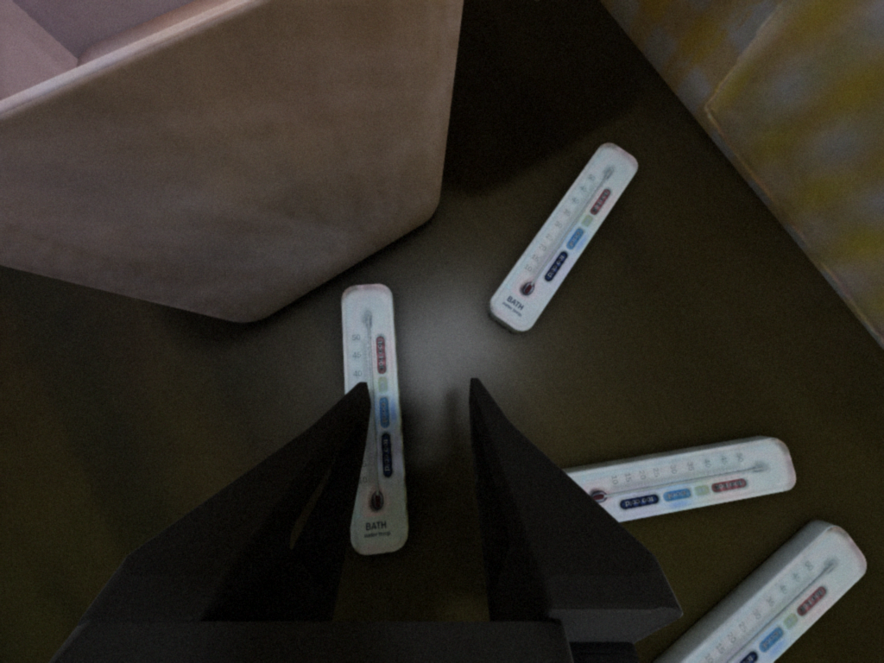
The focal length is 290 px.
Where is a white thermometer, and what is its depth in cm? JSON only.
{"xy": [520, 305], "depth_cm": 17.5}
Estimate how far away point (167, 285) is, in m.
0.103
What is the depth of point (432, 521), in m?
0.164
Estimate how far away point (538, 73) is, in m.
0.211
